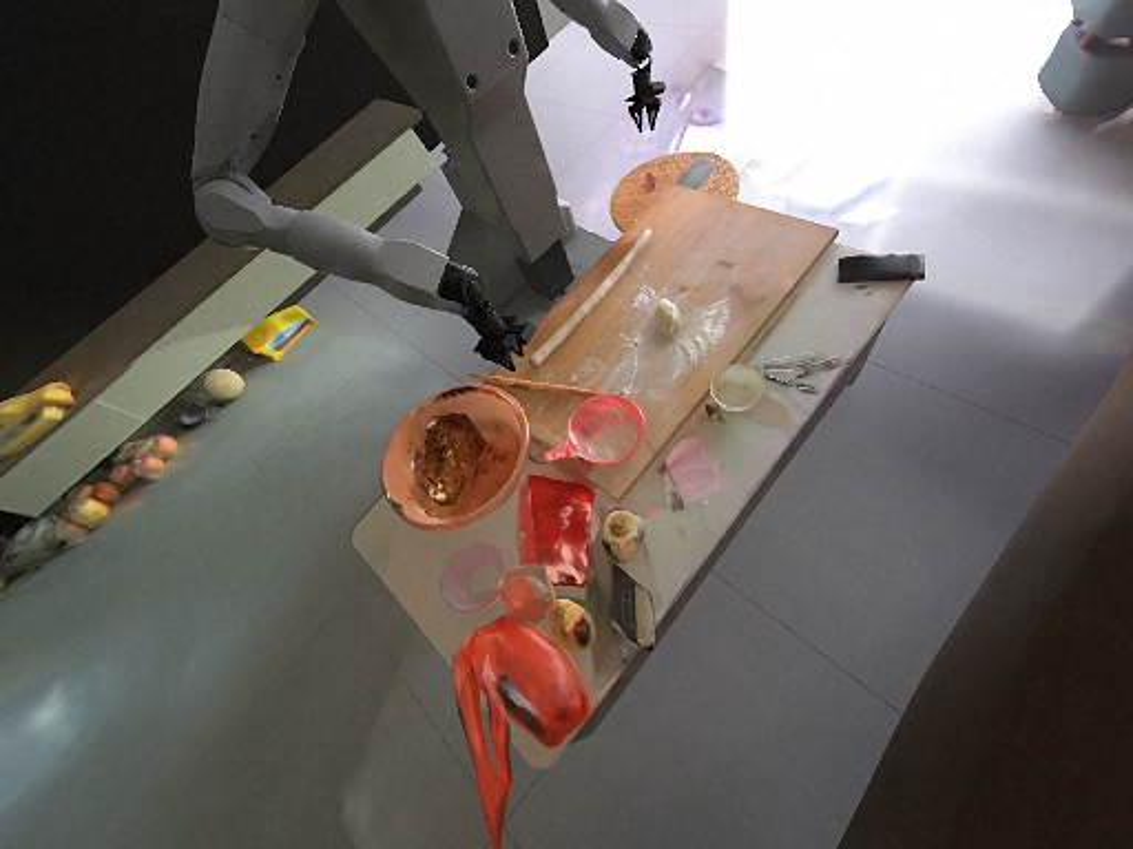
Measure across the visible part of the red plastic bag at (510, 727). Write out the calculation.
Physical size ≈ 20.6 cm
Endpoints: (466, 739), (590, 708)
Size in pixels = √((590 - 466)² + (739 - 708)²) = 128 px
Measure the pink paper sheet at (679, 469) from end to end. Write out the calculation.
Physical size ≈ 10.6 cm
Endpoints: (661, 479), (707, 456)
Size in pixels = √((707 - 661)² + (479 - 456)²) = 51 px
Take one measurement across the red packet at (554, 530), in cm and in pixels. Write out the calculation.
Physical size ≈ 12.2 cm
Endpoints: (533, 529), (590, 534)
Size in pixels = √((590 - 533)² + (534 - 529)²) = 57 px
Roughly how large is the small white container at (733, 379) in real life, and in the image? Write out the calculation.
Physical size ≈ 9.9 cm
Endpoints: (737, 365), (737, 410)
Size in pixels = 410 - 365 = 45 px
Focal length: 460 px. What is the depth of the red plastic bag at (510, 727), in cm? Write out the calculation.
Distance from the camera = focal length · physical size / size in pixels = 460 · 20.6 / 128 = 74.0 cm
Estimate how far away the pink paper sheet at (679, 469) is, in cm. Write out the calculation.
Distance from the camera = focal length · physical size / size in pixels = 460 · 10.6 / 51 = 95.6 cm
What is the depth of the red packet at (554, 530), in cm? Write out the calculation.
Distance from the camera = focal length · physical size / size in pixels = 460 · 12.2 / 57 = 98.5 cm
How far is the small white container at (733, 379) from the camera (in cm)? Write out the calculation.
Distance from the camera = focal length · physical size / size in pixels = 460 · 9.9 / 45 = 101.2 cm
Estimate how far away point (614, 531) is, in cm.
90.8
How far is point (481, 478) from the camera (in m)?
1.090
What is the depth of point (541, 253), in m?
1.381
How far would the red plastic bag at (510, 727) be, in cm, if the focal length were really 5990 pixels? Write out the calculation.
Distance from the camera = focal length · physical size / size in pixels = 5990 · 20.6 / 128 = 964.0 cm
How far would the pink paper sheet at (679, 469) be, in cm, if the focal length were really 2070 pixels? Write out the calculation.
Distance from the camera = focal length · physical size / size in pixels = 2070 · 10.6 / 51 = 430.2 cm
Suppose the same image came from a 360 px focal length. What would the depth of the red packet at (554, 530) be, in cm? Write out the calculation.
Distance from the camera = focal length · physical size / size in pixels = 360 · 12.2 / 57 = 77.1 cm
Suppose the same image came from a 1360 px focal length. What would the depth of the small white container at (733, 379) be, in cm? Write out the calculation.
Distance from the camera = focal length · physical size / size in pixels = 1360 · 9.9 / 45 = 299.2 cm
